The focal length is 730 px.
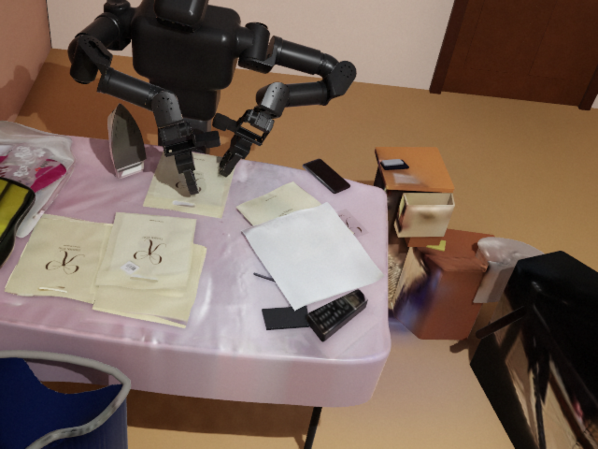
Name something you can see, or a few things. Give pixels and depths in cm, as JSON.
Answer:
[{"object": "flat black slab", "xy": [281, 318], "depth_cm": 205.3}, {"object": "cream open container", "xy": [422, 213], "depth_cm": 269.7}, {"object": "white paper sheet", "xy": [312, 258], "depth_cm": 224.3}]

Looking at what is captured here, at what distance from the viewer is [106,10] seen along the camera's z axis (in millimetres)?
2337

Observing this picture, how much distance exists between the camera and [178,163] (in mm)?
2254

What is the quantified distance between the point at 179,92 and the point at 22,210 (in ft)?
2.174

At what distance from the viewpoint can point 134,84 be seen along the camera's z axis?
2.132 metres

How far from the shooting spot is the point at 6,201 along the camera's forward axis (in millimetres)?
2166

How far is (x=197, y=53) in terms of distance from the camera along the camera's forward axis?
2.342 metres

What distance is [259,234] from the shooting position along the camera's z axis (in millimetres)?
2286

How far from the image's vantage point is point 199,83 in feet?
7.969

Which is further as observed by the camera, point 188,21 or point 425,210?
point 425,210

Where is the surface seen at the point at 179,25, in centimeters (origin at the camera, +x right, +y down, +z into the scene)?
(-36.4, -60.7, 223.9)

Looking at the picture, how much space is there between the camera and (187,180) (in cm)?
229.2

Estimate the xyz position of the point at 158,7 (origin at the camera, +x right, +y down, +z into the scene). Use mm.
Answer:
(-423, -650, 2201)

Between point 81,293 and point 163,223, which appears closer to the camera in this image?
point 81,293

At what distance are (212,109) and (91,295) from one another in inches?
32.72

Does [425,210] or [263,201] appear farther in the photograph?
[425,210]

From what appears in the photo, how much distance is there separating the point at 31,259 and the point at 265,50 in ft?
3.208

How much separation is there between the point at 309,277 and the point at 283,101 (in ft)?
1.861
